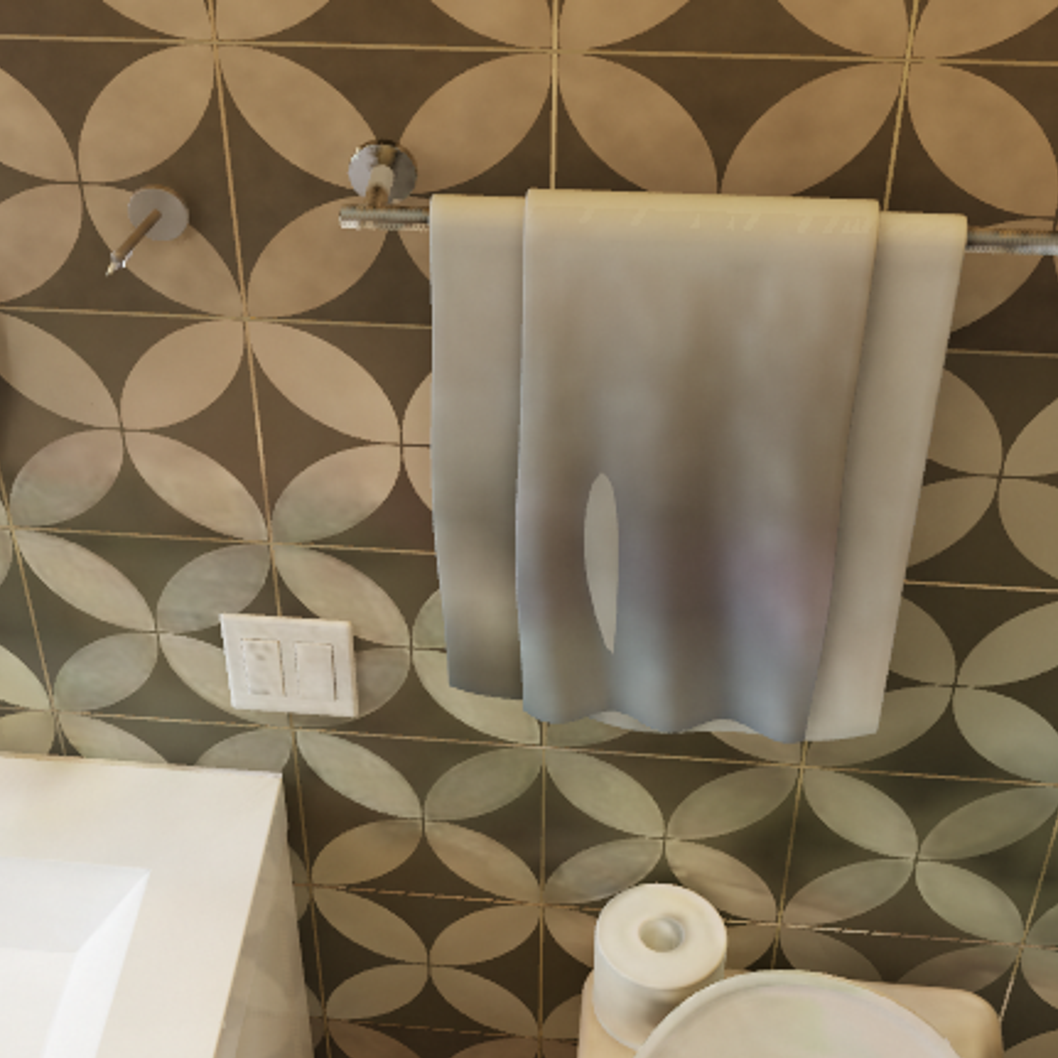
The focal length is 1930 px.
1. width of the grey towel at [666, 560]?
0.35 metres
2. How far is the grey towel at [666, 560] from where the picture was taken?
1.43 metres
